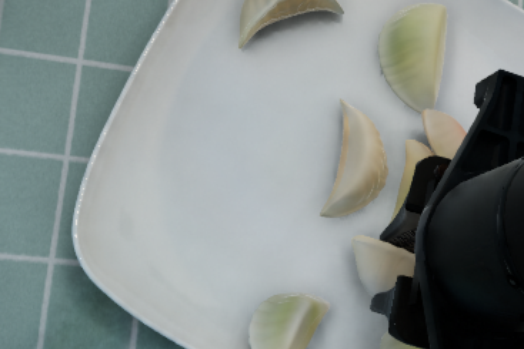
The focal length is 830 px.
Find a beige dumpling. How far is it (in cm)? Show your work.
Location: (361, 190)
Edge pixels: (350, 213), (367, 116)
Span in pixels = sqrt((367 - 350)^2 + (213 - 116)^2) = 98 px
Actual span: about 4.7 cm
Depth = focal length * actual span / span in pixels = 830 * 4.7 / 98 = 39.8 cm
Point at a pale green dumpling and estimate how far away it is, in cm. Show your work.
Location: (301, 316)
Edge pixels: (251, 316), (305, 347)
Span in pixels = sqrt((305 - 251)^2 + (347 - 316)^2) = 62 px
Actual span: about 2.8 cm
Depth = focal length * actual span / span in pixels = 830 * 2.8 / 62 = 37.5 cm
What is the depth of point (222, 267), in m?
0.38
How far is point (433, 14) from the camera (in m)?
0.41
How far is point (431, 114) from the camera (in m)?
0.40
